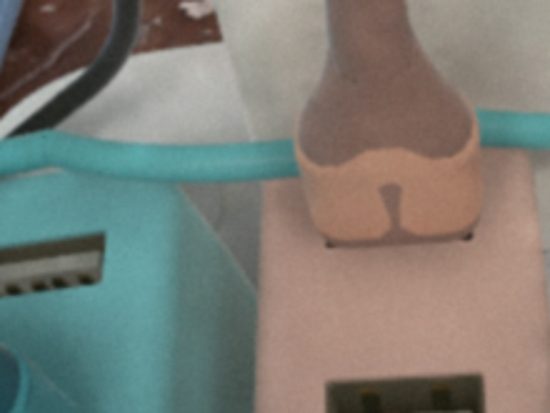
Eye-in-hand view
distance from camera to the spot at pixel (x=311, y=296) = 12.0cm
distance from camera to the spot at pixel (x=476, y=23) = 13.2cm
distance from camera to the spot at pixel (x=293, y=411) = 11.4cm
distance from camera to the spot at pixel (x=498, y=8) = 13.0cm
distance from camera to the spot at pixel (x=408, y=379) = 11.5cm
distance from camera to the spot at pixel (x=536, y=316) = 11.6cm
